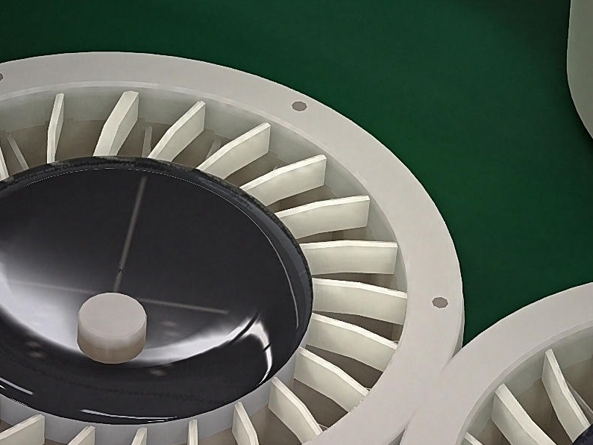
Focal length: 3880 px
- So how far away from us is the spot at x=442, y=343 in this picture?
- about 78.7 centimetres
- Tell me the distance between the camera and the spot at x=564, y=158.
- about 104.4 centimetres
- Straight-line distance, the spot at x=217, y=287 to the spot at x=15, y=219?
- about 4.6 centimetres
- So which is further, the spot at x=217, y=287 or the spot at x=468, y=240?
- the spot at x=468, y=240
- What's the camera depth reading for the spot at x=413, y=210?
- about 81.6 centimetres
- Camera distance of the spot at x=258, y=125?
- about 83.8 centimetres
